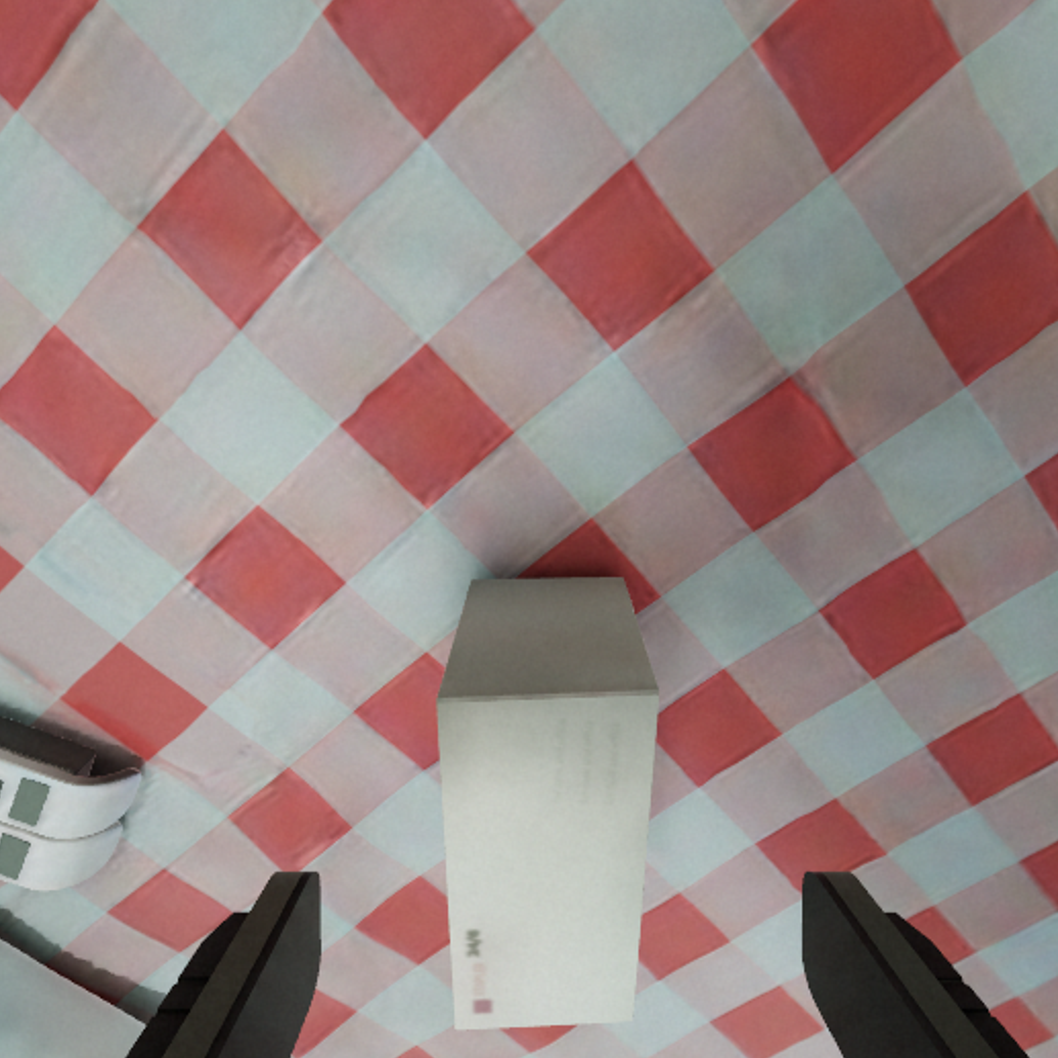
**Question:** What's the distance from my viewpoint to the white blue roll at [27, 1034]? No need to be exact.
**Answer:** 21 cm

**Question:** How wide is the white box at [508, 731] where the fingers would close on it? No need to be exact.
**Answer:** 5 cm

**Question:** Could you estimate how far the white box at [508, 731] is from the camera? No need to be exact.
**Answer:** 12 cm

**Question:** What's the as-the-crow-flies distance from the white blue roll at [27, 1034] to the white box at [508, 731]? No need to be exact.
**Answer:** 27 cm

